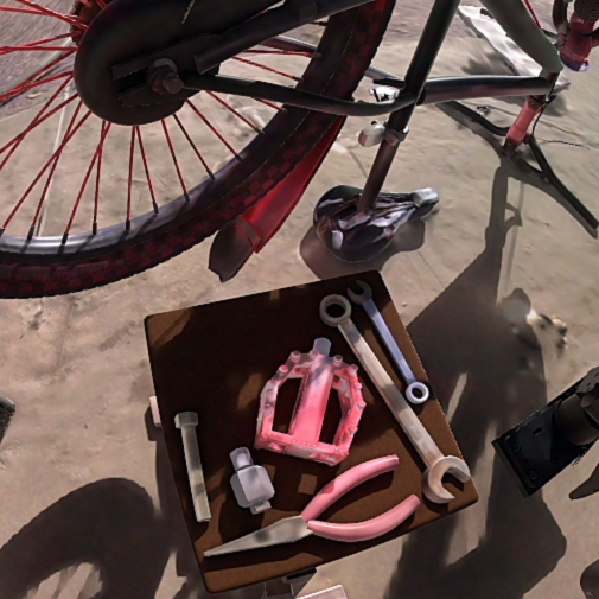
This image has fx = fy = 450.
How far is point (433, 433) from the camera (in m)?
0.344
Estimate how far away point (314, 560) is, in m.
0.275
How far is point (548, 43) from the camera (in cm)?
64.7
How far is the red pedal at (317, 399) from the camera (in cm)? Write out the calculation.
Physical span ≈ 7.3 cm
Edges: (264, 387), (362, 410)
Apparent span = sqrt((362 - 264)^2 + (410 - 387)^2) = 101 px
Distance from the camera = focal length * physical span / apparent span = 450 * 7.3 / 101 = 32.5 cm
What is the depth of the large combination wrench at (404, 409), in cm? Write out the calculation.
Physical span ≈ 17.4 cm
Edges: (336, 294), (443, 475)
Apparent span = sqrt((443 - 336)^2 + (475 - 294)^2) = 210 px
Distance from the camera = focal length * physical span / apparent span = 450 * 17.4 / 210 = 37.3 cm
